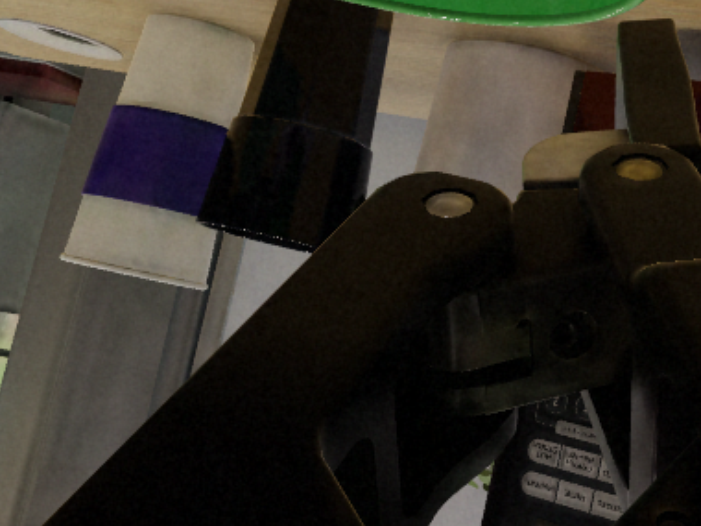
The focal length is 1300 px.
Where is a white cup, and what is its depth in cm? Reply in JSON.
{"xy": [161, 154], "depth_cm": 77.6}
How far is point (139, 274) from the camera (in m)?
0.76
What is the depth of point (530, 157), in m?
0.14
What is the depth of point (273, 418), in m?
0.10
